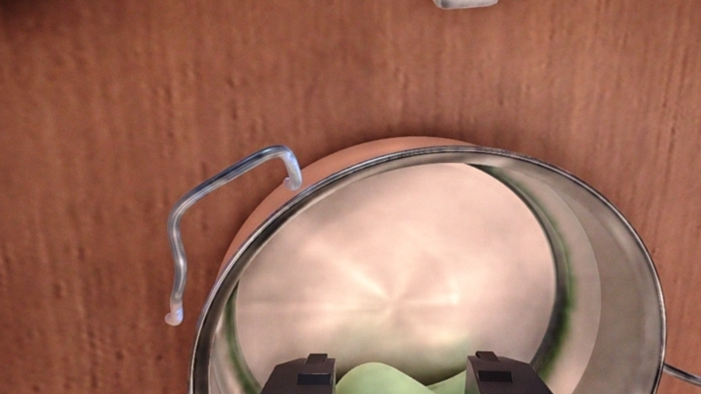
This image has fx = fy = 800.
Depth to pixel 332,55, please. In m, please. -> 0.16 metres.
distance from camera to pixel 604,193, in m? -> 0.19 metres.
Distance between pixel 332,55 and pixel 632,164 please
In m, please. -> 0.08 metres.
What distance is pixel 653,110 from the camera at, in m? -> 0.18 metres.
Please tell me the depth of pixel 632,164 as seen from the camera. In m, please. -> 0.19 metres.
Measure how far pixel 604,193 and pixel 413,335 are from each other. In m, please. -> 0.06 metres.
